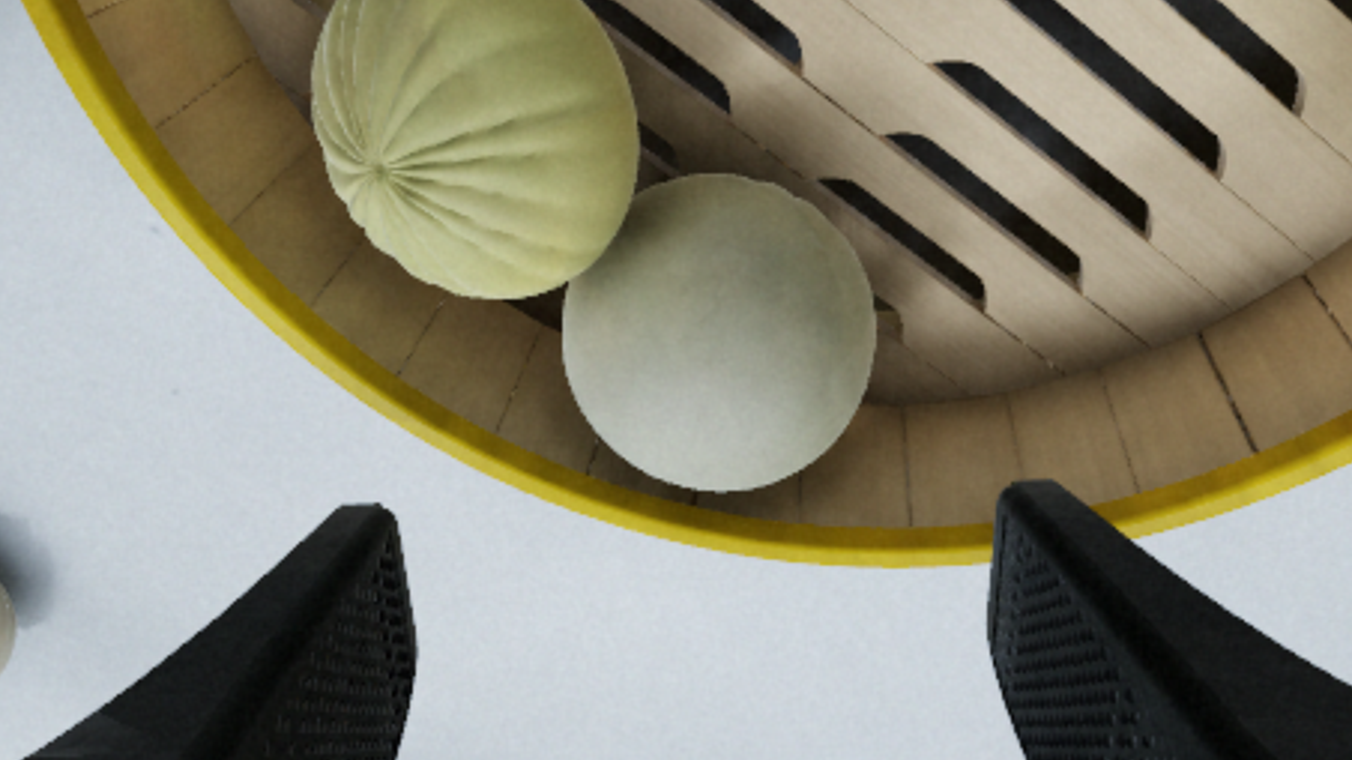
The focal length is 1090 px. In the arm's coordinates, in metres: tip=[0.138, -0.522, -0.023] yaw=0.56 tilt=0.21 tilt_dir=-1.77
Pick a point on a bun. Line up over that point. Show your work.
Bun: pixel (725, 366)
Where the gripper would land: (733, 346)
Gap right in the image ≈ -0.002 m
Gap up in the image ≈ -0.003 m
Image right, in the arm's axes = (cos(yaw), sin(yaw)) = (cos(0.56), sin(0.56)) = (0.847, 0.531)
Image up, in the arm's axes = (-sin(yaw), cos(yaw)) = (-0.531, 0.847)
Move = gap right * image right + gap up * image up = -0.002 * (0.847, 0.531) + (-0.003) * (-0.531, 0.847) = (0.000, -0.004) m
Goal = tip + move = (0.138, -0.522) + (0.000, -0.004) = (0.138, -0.526) m
Distance to move = sqrt(0.000^2 + (-0.004)^2) = 0.004 m
Lined up before moving (within 0.02 m)? 0.004 < 0.02, so yes
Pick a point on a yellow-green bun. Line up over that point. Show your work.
Yellow-green bun: pixel (501, 91)
Where the gripper would land: (733, 346)
Gap right in the image ≈ -0.031 m
Gap up in the image ≈ 0.036 m
Image right, in the arm's axes = (cos(yaw), sin(yaw)) = (cos(0.56), sin(0.56)) = (0.847, 0.531)
Image up, in the arm's axes = (-sin(yaw), cos(yaw)) = (-0.531, 0.847)
Move = gap right * image right + gap up * image up = -0.031 * (0.847, 0.531) + 0.036 * (-0.531, 0.847) = (-0.045, 0.014) m
Goal = tip + move = (0.138, -0.522) + (-0.045, 0.014) = (0.093, -0.508) m
Distance to move = sqrt((-0.045)^2 + 0.014^2) = 0.047 m
Lined up before moving (within 0.02 m)? 0.047 >= 0.02, so no
